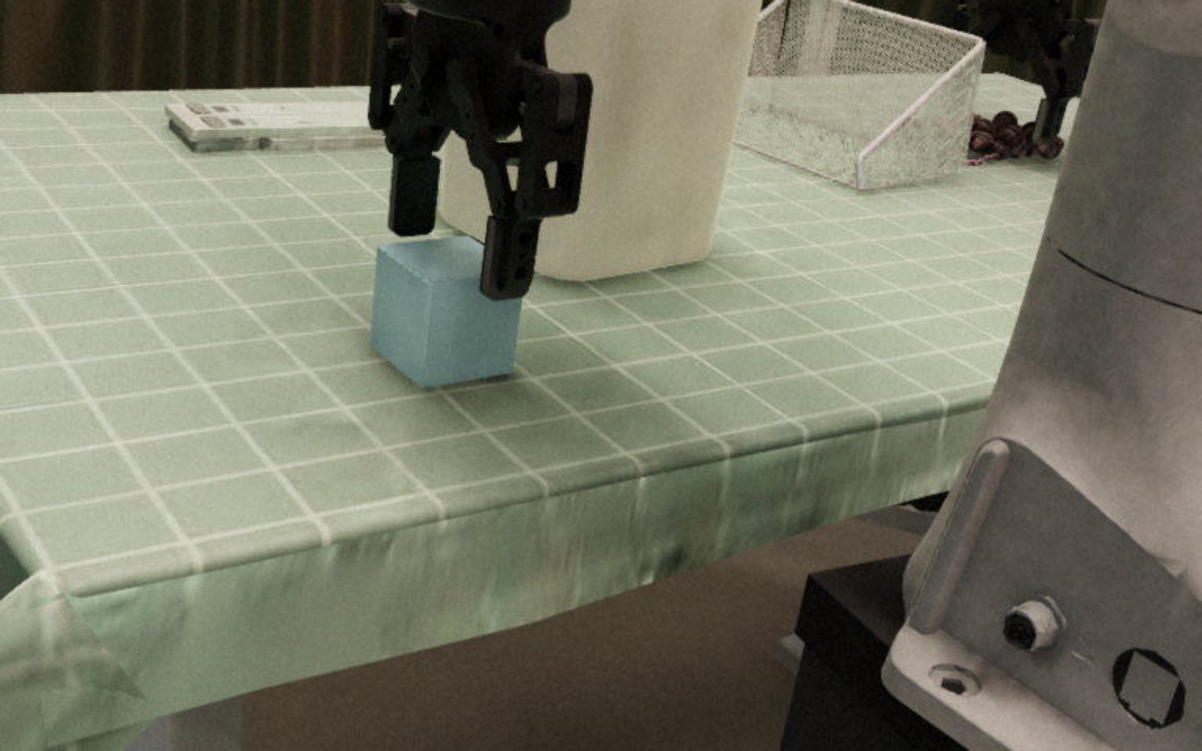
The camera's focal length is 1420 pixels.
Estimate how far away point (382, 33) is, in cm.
65.1
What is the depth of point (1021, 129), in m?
1.224
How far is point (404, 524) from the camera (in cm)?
54.5
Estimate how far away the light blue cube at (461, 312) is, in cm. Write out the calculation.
True size ≈ 7.1 cm
Edges: (372, 306), (519, 317)
Size in the image = sqrt((519 - 372)^2 + (317 - 306)^2) = 147 px
Distance = focal length * true size / size in the image = 1420 * 7.1 / 147 = 68.6 cm
